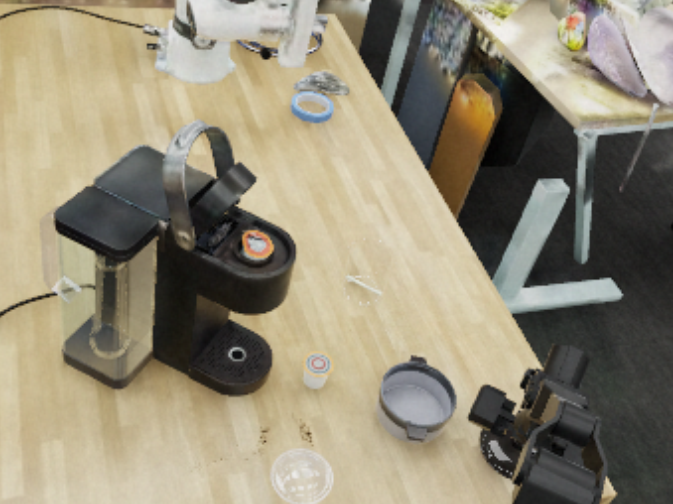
How far away from the viewer does the black coffee maker at (x=185, y=296) sit?

3.9 ft

What distance is the clear plastic lid at (x=292, y=475) from the camera at?

3.9 ft

Does the grey round pot at (x=413, y=401) or the surface at (x=564, y=314) sit farther from the camera?

the surface at (x=564, y=314)

I want the depth gap: how far behind the surface at (x=429, y=487) is the surface at (x=394, y=316)?

0.8 ft

What is the depth value of the surface at (x=265, y=161)?

5.7 ft

Work out how far the surface at (x=28, y=298) is from the camera's viewpoint.

4.4 ft

What's the depth to the surface at (x=300, y=175)?

5.6 ft

What's the distance to the surface at (x=320, y=179) from the camera position?

5.6 ft

